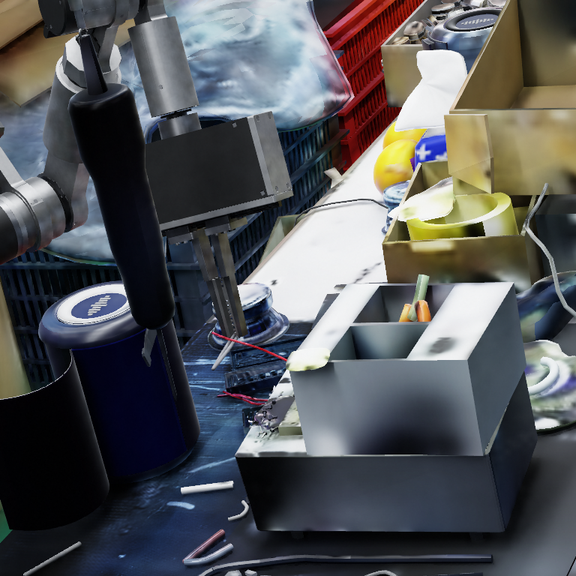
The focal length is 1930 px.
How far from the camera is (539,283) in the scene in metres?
1.793

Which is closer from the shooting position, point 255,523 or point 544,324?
point 255,523

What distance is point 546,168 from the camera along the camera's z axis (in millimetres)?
1847

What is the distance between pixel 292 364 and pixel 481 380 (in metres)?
0.141

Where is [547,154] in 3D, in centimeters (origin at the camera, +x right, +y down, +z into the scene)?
(24.7, -12.7, 183.9)

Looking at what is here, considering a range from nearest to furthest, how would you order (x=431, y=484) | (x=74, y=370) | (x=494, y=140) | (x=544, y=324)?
(x=431, y=484), (x=74, y=370), (x=544, y=324), (x=494, y=140)

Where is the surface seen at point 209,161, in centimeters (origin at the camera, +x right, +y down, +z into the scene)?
(-6.8, -10.9, 166.9)

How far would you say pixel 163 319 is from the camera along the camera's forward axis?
1.548 meters

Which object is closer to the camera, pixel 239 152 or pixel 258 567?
pixel 258 567

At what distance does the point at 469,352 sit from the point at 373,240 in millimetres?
655

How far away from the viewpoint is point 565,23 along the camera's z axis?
208.6cm

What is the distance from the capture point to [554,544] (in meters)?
1.446

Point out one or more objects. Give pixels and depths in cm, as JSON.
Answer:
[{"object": "black tool handle", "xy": [123, 194], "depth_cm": 149.7}, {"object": "grey box", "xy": [377, 433], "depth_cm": 144.2}]

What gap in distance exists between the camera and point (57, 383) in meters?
1.557

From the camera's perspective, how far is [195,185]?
167.8cm

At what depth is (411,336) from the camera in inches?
57.97

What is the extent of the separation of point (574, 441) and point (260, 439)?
0.871 ft

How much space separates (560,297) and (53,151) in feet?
1.591
